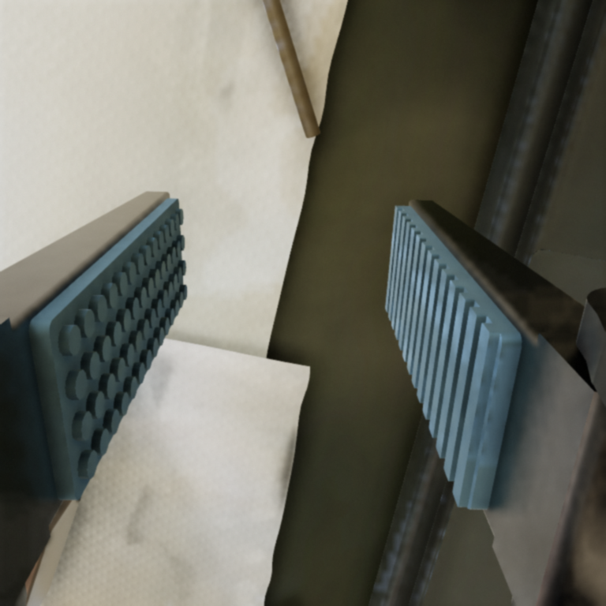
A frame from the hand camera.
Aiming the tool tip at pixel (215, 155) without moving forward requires 1.0 inches left and 0.4 inches up.
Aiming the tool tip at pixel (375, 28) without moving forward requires 1.0 inches right and 1.9 inches up.
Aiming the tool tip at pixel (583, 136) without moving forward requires 3.0 inches right and 0.8 inches up.
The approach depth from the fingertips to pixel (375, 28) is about 3.1 inches.
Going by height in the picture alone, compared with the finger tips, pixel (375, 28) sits higher.
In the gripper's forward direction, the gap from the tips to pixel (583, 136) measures 1.5 inches.
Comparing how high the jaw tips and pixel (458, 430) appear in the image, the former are higher.
